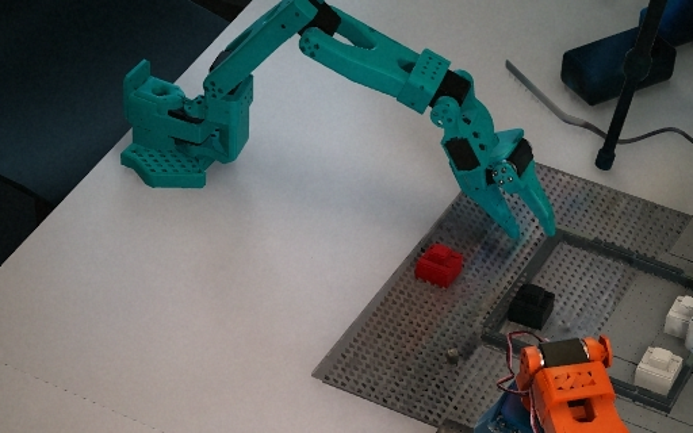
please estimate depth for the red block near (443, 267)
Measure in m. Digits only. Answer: 1.99
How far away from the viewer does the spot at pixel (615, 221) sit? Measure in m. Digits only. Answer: 2.09
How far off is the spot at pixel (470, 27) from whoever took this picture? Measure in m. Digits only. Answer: 2.34
